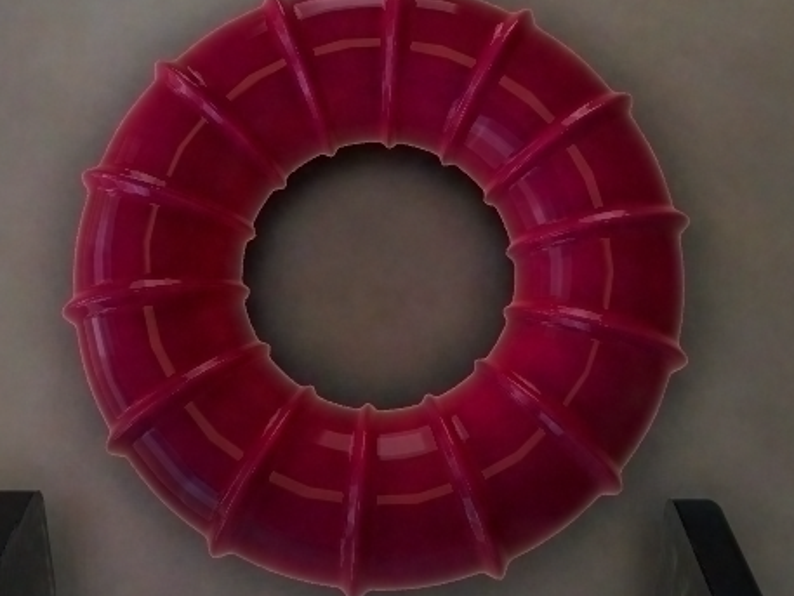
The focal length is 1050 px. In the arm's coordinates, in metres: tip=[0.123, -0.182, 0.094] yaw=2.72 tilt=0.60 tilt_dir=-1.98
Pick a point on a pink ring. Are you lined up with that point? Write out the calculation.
Pink ring: pixel (357, 44)
Spot straight below the gripper: (358, 496)
Error right in the picture ≈ 0.000 m
Error up in the picture ≈ 0.066 m
Picture right, in the arm's axes = (cos(yaw), sin(yaw)) = (cos(2.72), sin(2.72)) = (-0.912, 0.409)
Picture up, in the arm's axes = (-sin(yaw), cos(yaw)) = (-0.409, -0.912)
Move = error right * picture right + error up * picture up = 0.000 * (-0.912, 0.409) + 0.066 * (-0.409, -0.912) = (-0.027, -0.060) m
New position = tip + move = (0.123, -0.182) + (-0.027, -0.060) = (0.096, -0.242) m
Distance to move = sqrt((-0.027)^2 + (-0.060)^2) = 0.066 m
Lined up (within 0.02 m)? 0.066 >= 0.02, so no
